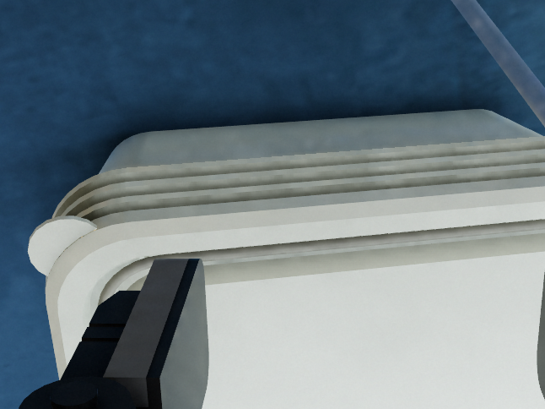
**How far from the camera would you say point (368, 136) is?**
About 310 mm.

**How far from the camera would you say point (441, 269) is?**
About 274 mm.

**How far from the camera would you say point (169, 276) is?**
About 139 mm.

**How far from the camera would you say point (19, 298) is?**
About 359 mm.

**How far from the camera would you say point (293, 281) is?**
About 267 mm.

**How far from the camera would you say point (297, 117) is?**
About 334 mm.

